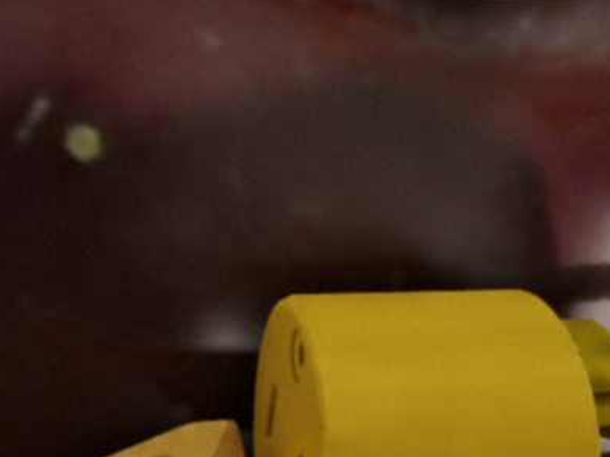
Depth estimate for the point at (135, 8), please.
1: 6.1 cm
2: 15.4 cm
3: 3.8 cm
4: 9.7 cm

4: 9.7 cm

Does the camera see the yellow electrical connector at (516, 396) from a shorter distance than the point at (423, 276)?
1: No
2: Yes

2: Yes

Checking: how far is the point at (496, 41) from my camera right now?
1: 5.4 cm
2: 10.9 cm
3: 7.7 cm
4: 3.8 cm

2: 10.9 cm

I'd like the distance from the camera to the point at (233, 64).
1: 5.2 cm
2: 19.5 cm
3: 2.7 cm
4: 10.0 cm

4: 10.0 cm

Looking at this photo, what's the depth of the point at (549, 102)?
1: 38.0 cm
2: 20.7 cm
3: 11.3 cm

3: 11.3 cm

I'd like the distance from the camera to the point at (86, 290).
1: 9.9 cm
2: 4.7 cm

1: 9.9 cm

